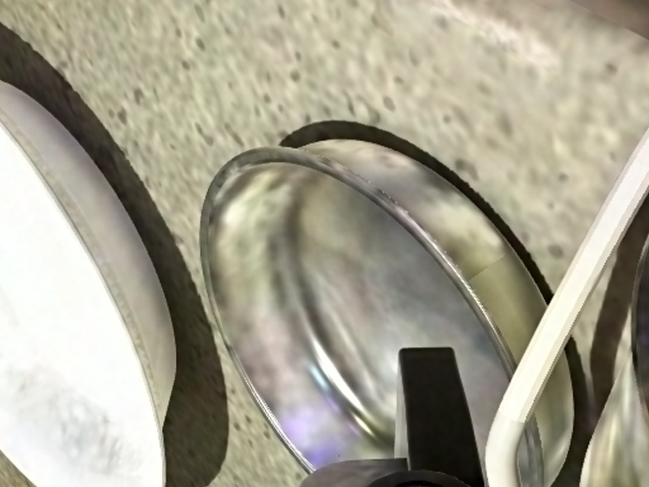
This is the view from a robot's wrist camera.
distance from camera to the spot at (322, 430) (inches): 16.6
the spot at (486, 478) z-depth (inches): 15.5
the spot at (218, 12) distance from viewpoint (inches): 15.2
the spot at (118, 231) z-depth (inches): 18.9
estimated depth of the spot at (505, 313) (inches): 12.6
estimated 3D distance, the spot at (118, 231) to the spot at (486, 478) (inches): 6.6
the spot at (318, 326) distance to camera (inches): 16.7
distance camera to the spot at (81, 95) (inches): 18.8
